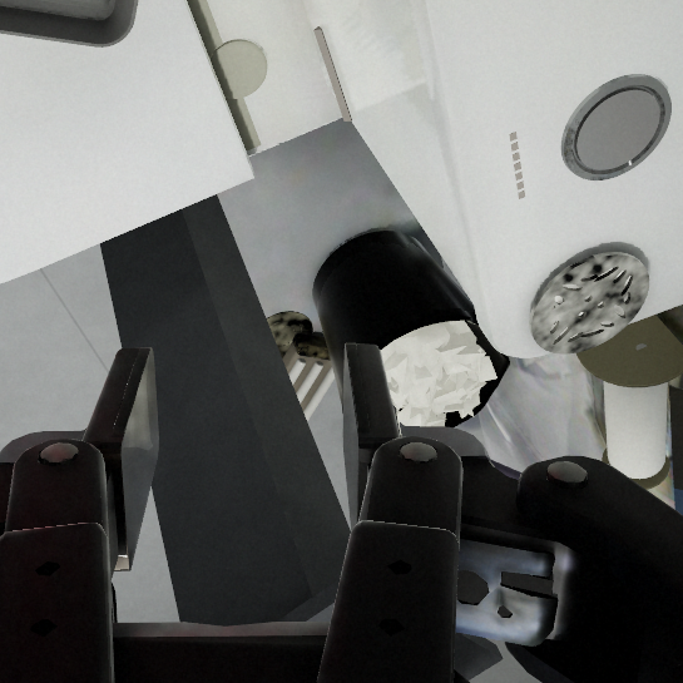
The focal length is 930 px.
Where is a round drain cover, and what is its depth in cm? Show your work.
Location: (577, 305)
Opposite edges: (537, 344), (640, 262)
Size in the image = √((640 - 537)² + (344 - 262)²) = 132 px
Actual size ≈ 8.1 cm
Depth = focal length · actual size / size in the image = 930 · 8.1 / 132 = 57.1 cm
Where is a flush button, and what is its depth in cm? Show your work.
Location: (620, 110)
Opposite edges: (582, 162), (651, 94)
Size in the image = √((651 - 582)² + (162 - 94)²) = 97 px
Actual size ≈ 5.0 cm
Depth = focal length · actual size / size in the image = 930 · 5.0 / 97 = 47.9 cm
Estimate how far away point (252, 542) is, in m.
0.712
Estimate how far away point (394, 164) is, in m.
0.702
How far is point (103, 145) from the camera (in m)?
0.808
